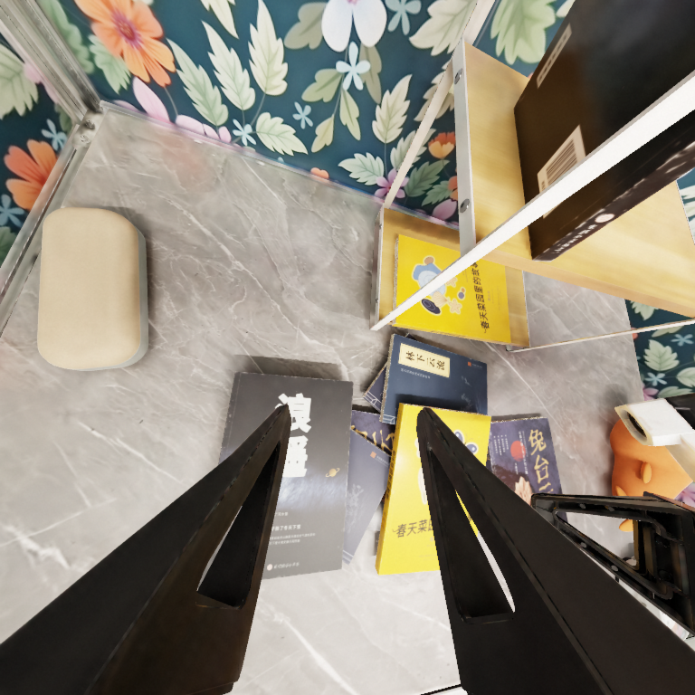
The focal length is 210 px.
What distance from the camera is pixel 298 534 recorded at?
0.756ft

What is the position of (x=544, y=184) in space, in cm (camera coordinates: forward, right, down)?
(14.1, 13.3, -11.0)

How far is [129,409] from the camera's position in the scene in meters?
0.24

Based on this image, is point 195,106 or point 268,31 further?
point 195,106

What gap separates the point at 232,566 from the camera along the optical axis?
2.80 inches

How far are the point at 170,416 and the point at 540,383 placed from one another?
0.61m

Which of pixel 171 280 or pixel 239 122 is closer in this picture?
pixel 171 280

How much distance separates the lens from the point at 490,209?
0.479ft

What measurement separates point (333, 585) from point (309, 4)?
0.66 m

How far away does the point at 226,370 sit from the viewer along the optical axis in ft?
0.89

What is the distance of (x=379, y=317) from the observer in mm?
303

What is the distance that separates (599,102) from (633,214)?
0.536 feet

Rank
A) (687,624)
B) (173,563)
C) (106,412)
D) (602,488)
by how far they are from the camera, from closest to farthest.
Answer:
(173,563), (687,624), (106,412), (602,488)

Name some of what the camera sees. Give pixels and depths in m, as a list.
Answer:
- beige oblong case (89, 318): 0.207 m
- dark blue book (414, 378): 0.309 m
- wooden shelf (624, 262): 0.179 m

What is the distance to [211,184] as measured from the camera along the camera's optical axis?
312 mm

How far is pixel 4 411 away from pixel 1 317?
0.11 metres

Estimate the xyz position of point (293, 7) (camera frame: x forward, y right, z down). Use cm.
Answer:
(22.2, -5.7, -35.9)

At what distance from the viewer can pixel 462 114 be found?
0.16 meters
